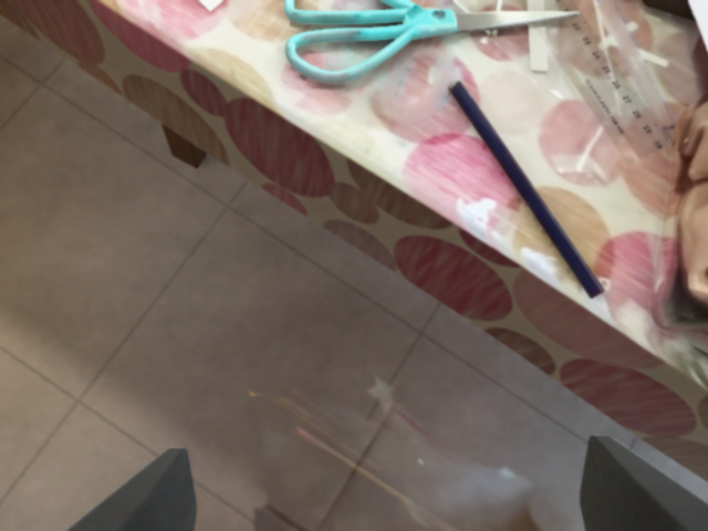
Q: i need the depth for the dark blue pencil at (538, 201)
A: 36.0 cm
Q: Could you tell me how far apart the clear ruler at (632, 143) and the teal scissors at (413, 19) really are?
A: 13.7 cm
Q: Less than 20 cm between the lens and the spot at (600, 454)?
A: yep
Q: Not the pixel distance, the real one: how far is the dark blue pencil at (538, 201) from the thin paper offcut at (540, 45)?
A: 9.7 cm
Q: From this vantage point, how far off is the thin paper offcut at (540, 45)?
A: 39.3 cm
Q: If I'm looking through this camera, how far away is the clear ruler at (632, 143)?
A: 38.1 cm
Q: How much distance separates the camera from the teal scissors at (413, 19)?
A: 37.9 cm
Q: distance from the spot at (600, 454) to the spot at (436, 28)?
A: 31.9 cm
